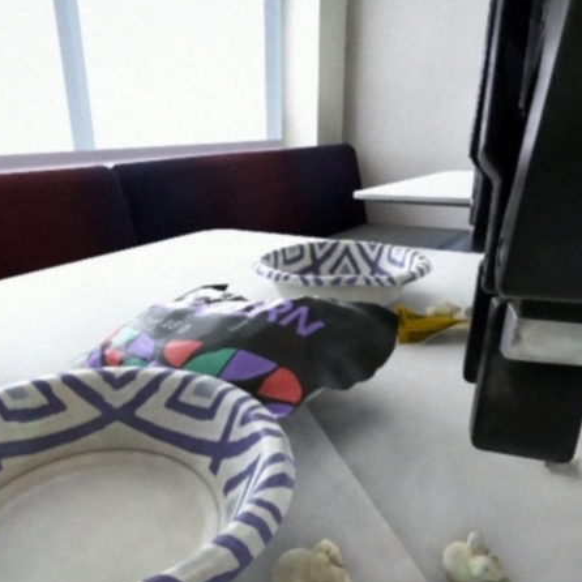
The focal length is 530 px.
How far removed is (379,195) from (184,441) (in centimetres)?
105.0

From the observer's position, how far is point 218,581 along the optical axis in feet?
0.414

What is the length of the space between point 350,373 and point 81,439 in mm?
129

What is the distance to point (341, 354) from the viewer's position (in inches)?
10.11

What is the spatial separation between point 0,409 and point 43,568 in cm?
7.5

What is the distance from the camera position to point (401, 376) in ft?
1.065

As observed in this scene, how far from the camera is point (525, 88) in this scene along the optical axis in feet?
0.385

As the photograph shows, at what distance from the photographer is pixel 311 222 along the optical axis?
2.044 m

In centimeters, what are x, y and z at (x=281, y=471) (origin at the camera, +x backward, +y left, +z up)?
(-16.6, 0.4, -5.9)

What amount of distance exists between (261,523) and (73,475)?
11.4 cm

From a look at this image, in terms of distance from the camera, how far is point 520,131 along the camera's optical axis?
11.0 centimetres

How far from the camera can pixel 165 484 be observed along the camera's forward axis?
0.212 m

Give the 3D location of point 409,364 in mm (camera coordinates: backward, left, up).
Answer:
(-342, -73, -49)

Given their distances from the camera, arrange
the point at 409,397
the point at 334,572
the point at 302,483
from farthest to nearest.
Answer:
the point at 409,397 > the point at 302,483 > the point at 334,572

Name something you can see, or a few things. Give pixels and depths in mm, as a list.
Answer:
- white blue patterned bowl [116, 484]: 211 mm
- yellow wrapper [423, 326]: 375 mm

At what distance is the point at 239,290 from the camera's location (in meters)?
0.505

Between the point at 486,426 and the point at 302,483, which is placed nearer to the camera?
the point at 486,426
